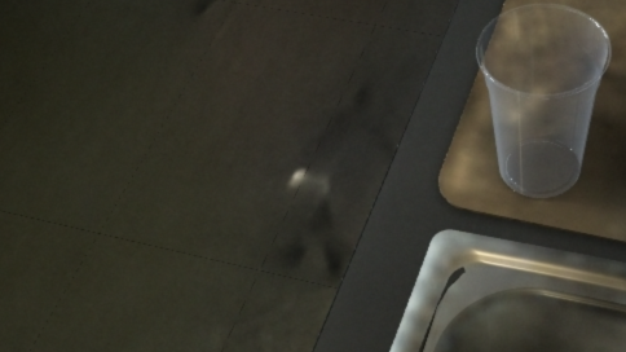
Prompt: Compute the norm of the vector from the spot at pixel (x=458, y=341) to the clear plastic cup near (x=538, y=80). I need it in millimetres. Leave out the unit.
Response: 193

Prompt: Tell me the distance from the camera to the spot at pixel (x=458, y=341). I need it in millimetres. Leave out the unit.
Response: 749

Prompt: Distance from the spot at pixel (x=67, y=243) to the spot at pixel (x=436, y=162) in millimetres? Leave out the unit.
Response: 1229

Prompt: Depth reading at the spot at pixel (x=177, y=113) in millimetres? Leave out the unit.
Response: 2108

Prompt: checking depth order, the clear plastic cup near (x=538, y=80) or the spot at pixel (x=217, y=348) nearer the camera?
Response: clear plastic cup near (x=538, y=80)

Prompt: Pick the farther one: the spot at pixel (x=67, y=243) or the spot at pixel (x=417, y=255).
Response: spot at pixel (x=67, y=243)

